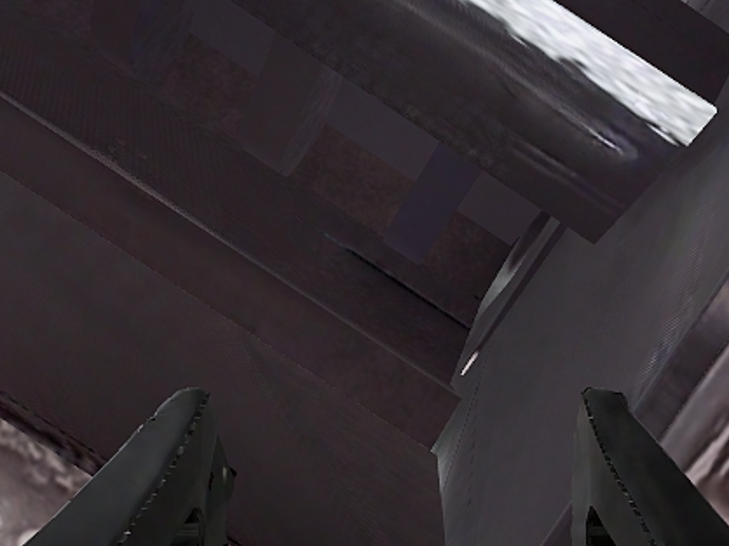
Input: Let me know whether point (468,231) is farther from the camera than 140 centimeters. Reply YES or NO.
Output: NO
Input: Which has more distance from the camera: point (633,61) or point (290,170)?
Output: Point (290,170)
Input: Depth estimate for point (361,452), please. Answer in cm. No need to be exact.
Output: 38 centimeters
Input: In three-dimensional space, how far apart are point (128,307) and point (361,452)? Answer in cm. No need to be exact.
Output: 13 centimeters
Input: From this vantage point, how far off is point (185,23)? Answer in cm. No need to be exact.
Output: 70 centimeters
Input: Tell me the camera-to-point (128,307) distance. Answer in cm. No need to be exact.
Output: 38 centimeters
